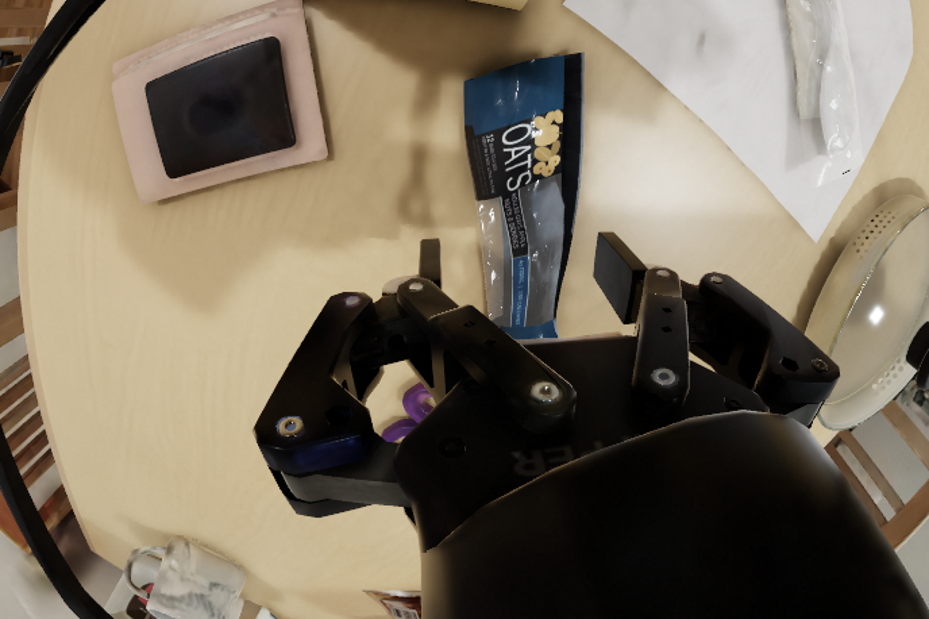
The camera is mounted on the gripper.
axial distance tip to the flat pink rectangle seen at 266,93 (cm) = 2.0
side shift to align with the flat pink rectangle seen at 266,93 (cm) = left by 10.5
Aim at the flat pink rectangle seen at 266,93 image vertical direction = up
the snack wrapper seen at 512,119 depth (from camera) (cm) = 15.9
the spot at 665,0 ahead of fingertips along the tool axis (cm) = 2.4
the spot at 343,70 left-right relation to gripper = left
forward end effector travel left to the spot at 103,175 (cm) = 3.8
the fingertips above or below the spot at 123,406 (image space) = above
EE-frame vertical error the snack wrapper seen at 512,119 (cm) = up by 5.3
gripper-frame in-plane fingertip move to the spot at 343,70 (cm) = left by 7.3 / up by 7.5
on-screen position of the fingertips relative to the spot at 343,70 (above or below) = below
